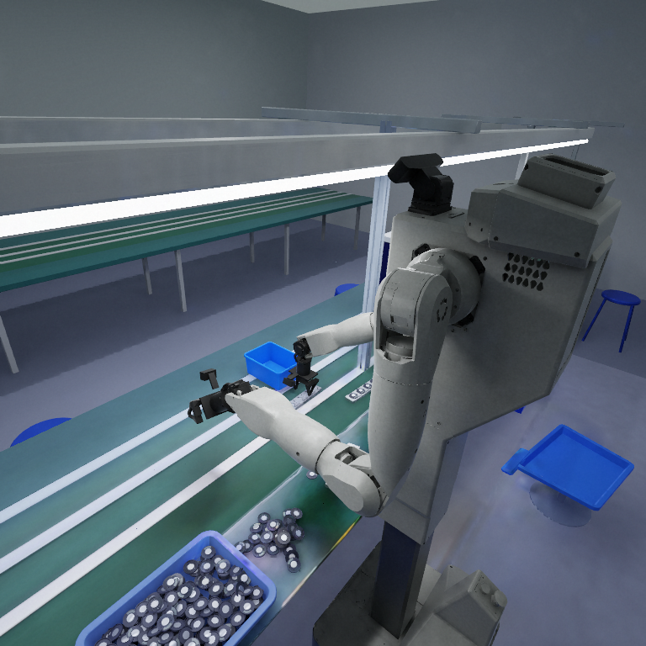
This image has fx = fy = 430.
**Question:** what depth is the green conveyor belt seen at <146, 500> at
**Answer:** 130.7 cm

**Question:** what depth is the dark-grey disc seen at <144, 622> at
**Answer:** 98.3 cm

**Question:** what depth is the spot at pixel <37, 119> at
**Answer:** 105.9 cm

**Question:** what depth is the spot at pixel <360, 167> at
**Answer:** 103.4 cm

**Question:** what depth is the spot at pixel <123, 569> at
**Answer:** 111.4 cm

